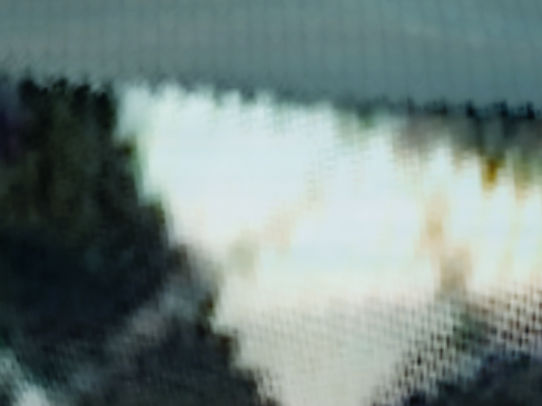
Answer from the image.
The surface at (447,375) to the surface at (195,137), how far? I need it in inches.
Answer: 0.8 in
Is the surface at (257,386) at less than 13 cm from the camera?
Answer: Yes
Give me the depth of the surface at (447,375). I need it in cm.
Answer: I'd say 6.7 cm.
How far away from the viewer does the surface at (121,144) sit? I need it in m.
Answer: Roughly 0.066 m from the viewpoint.
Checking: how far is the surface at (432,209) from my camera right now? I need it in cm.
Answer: Approximately 6.5 cm.
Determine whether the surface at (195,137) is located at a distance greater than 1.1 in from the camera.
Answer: Yes
